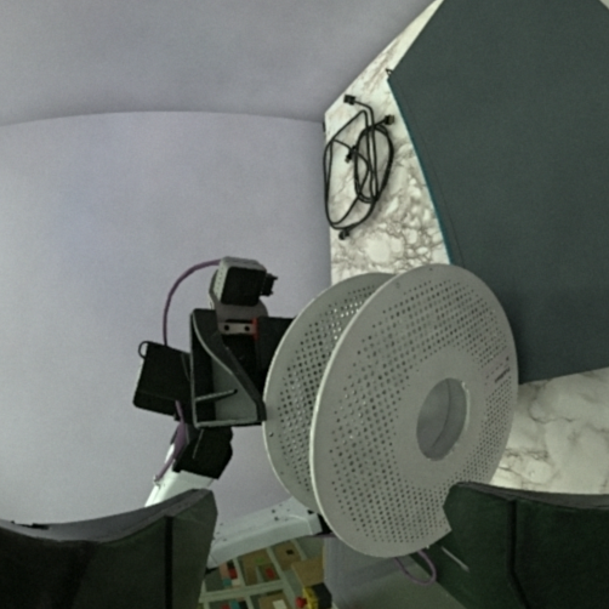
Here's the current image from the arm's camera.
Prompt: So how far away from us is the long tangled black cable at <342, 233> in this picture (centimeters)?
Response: 68.8 cm or so.

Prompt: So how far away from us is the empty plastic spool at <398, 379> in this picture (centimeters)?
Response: 19.2 cm or so.

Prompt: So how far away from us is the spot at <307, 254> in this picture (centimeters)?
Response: 81.8 cm or so.

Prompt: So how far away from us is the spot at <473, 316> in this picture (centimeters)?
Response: 22.8 cm or so.

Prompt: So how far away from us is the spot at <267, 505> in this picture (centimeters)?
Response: 80.5 cm or so.

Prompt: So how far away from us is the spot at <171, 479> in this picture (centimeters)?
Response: 37.8 cm or so.

